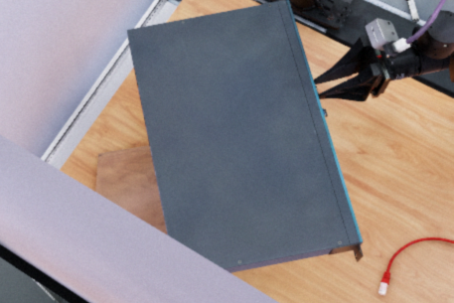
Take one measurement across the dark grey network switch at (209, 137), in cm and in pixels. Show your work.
True size ≈ 44.4 cm
Edges: (180, 19), (242, 270)
Size in pixels = √((242 − 180)² + (270 − 19)²) = 259 px
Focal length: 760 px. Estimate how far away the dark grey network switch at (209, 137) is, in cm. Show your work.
Distance from the camera = focal length × true size / size in pixels = 760 × 44.4 / 259 = 130.3 cm
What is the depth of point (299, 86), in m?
1.272
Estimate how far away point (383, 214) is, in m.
1.489
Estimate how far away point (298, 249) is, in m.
1.164
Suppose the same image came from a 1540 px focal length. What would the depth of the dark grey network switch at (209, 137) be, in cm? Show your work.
Distance from the camera = focal length × true size / size in pixels = 1540 × 44.4 / 259 = 264.0 cm
